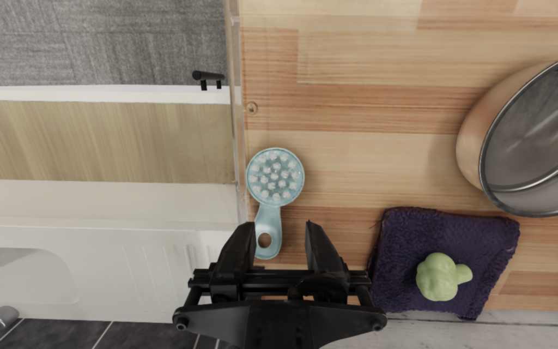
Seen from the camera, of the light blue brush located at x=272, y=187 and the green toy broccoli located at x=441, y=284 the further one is the green toy broccoli.
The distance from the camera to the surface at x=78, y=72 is 705 mm.
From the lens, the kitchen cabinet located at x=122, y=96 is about 265 mm away.
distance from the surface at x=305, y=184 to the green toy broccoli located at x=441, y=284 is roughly 122 mm
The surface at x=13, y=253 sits 296 mm from the camera.
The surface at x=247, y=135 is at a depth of 160 mm.
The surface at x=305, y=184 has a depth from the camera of 173 mm.
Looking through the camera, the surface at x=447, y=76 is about 142 mm away.
